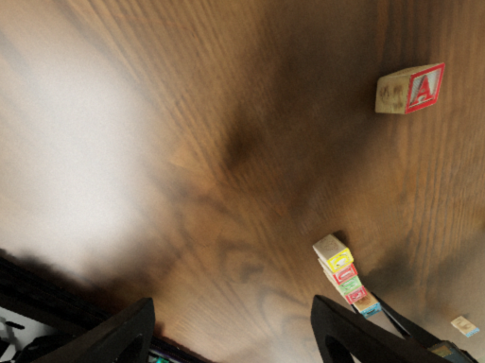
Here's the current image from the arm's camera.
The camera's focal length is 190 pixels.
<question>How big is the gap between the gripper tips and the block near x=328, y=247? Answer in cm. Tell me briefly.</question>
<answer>Around 20.6 cm, I'd say.</answer>
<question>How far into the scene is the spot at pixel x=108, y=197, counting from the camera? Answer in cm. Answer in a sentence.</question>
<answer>I'd say 18.2 cm.</answer>
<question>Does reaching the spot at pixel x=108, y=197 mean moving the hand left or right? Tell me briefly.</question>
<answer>Left, that's it.</answer>
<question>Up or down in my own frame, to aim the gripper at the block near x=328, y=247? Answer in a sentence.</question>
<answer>It's down.</answer>
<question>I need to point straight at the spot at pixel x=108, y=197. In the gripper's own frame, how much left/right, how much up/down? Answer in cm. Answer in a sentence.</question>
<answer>You'd move 11.2 cm to the left and 2.7 cm up.</answer>
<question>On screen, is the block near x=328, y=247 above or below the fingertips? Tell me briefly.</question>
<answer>In the photo, the block near x=328, y=247 is above the fingertips.</answer>
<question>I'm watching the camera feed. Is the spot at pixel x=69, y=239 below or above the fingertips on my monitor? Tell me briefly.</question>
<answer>The spot at pixel x=69, y=239 appears above the fingertips in the photo.</answer>
